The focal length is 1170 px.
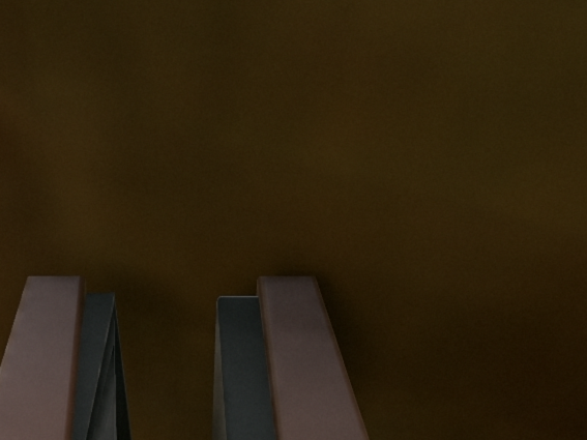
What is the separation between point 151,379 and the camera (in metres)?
0.109

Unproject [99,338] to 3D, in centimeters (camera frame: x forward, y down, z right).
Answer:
(7.9, 0.8, -1.3)

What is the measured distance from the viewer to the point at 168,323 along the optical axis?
101 mm

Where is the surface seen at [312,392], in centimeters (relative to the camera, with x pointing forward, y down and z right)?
(7.5, 1.1, 0.1)

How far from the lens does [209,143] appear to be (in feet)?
0.271

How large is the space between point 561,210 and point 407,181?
10mm

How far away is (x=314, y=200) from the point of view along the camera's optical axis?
84 millimetres

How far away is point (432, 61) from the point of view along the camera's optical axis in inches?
2.83

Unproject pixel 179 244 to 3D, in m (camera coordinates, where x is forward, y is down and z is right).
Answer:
(0.092, 0.002, -0.009)

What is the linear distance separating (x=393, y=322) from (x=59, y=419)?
0.103 ft

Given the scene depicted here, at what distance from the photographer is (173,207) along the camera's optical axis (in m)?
0.089

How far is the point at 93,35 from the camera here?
0.078 metres

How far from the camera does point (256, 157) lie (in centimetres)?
8.2

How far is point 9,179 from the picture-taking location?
9.2cm
